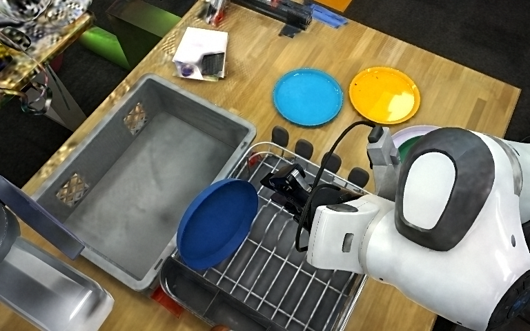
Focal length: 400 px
1. Which lies at a shorter distance from the camera: the yellow plate @ 387,90 or the dark blue plate @ 199,241?
The dark blue plate.
2. narrower than 27cm, the yellow plate @ 387,90? Return a boolean.
True
3. how wide would u say the white packet is
13.4cm.
4. What's the camera's distance to the white packet?
105.8cm.
5. width of the bright blue plate @ 321,94?
17.7cm.
